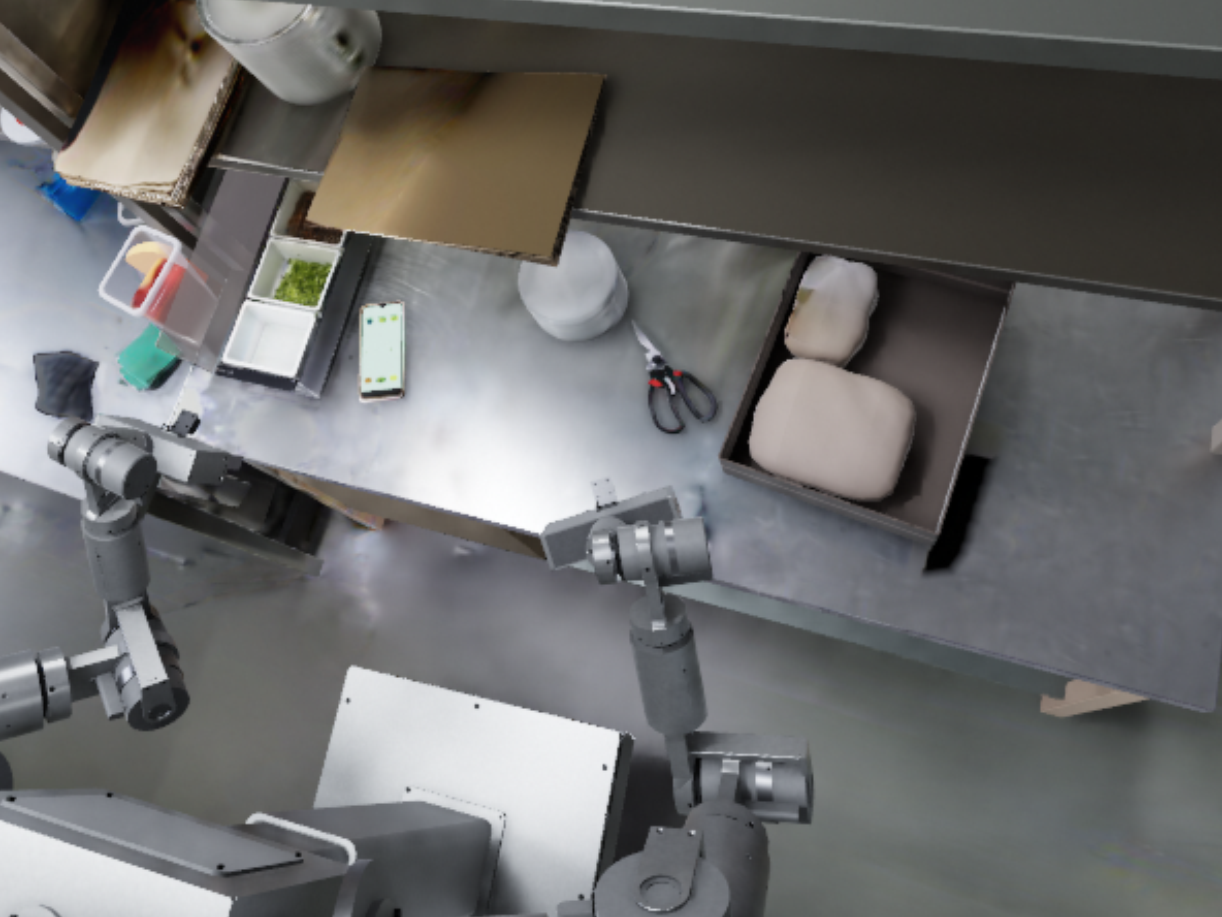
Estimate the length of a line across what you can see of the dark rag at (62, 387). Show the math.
Actual span ~ 12.0 cm
Endpoints: (59, 417), (67, 351)
Span in the image = sqrt((67 - 59)**2 + (417 - 351)**2) = 66 px
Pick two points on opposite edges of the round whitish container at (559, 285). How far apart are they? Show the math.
Actual span ~ 14.7 cm
Endpoints: (526, 307), (610, 254)
Span in the image = sqrt((610 - 526)**2 + (307 - 254)**2) = 99 px
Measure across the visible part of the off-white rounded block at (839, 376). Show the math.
Actual span ~ 16.8 cm
Endpoints: (789, 359), (912, 403)
Span in the image = sqrt((912 - 789)**2 + (403 - 359)**2) = 131 px
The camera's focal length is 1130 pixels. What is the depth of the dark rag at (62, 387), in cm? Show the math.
Distance from the camera = focal length * actual span / span in the image = 1130 * 12.0 / 66 = 205.5 cm
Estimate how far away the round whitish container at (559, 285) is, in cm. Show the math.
Distance from the camera = focal length * actual span / span in the image = 1130 * 14.7 / 99 = 167.8 cm
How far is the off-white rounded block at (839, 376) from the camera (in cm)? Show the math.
Distance from the camera = focal length * actual span / span in the image = 1130 * 16.8 / 131 = 144.9 cm
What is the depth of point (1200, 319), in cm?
149.7
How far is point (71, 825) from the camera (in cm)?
100.5
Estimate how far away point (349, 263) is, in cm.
182.7
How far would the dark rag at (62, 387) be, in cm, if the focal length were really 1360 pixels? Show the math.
Distance from the camera = focal length * actual span / span in the image = 1360 * 12.0 / 66 = 247.3 cm
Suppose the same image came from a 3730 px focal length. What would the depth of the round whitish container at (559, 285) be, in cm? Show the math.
Distance from the camera = focal length * actual span / span in the image = 3730 * 14.7 / 99 = 553.8 cm
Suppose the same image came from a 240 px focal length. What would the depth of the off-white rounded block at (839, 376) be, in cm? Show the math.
Distance from the camera = focal length * actual span / span in the image = 240 * 16.8 / 131 = 30.8 cm
